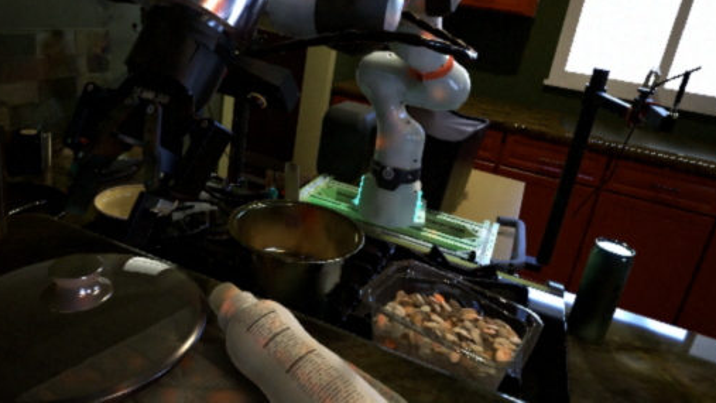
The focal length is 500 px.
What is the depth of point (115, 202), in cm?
75.5
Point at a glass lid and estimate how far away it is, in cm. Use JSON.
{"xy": [64, 330], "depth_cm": 34.1}
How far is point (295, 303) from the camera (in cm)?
60.1
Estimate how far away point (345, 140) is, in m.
1.452
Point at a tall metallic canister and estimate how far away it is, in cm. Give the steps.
Pixel: (606, 294)
Opposite edges: (581, 339), (617, 242)
Size in pixels = √((617 − 581)² + (339 − 242)²) = 103 px
True size ≈ 15.8 cm
Depth = focal length × true size / size in pixels = 500 × 15.8 / 103 = 76.7 cm
